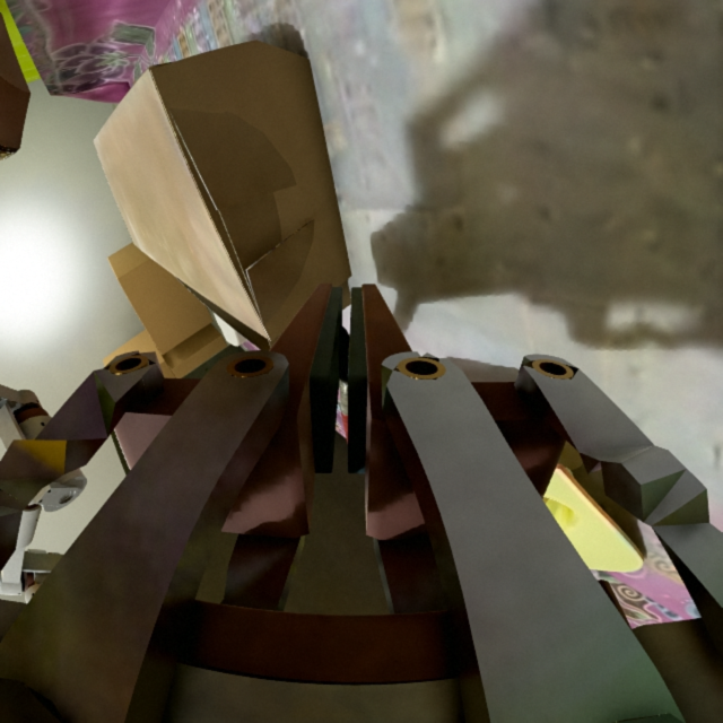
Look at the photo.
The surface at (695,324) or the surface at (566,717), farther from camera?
the surface at (695,324)

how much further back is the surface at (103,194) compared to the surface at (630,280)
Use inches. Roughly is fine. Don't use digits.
forty-nine inches

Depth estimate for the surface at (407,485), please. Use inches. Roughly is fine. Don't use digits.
two inches

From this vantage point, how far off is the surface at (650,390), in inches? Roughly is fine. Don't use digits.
three inches

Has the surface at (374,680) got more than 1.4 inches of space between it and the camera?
no

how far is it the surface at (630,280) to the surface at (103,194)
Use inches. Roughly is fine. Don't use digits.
seventy-six inches

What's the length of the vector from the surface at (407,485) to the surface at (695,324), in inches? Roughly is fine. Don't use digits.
three inches

